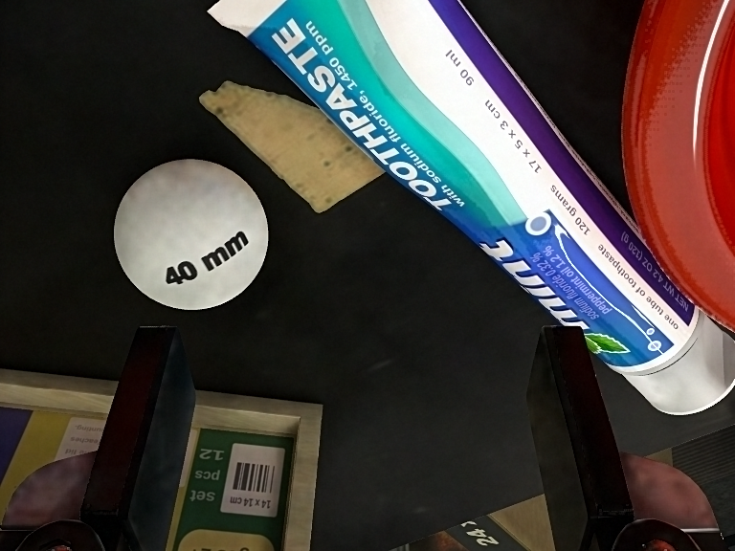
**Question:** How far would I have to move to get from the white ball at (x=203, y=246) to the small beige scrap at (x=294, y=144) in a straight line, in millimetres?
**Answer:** 41 mm

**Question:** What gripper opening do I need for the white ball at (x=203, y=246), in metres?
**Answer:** 0.038 m

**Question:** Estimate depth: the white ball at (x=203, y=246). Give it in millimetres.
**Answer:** 182 mm

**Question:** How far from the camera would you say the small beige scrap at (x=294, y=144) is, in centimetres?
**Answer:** 20.4 cm

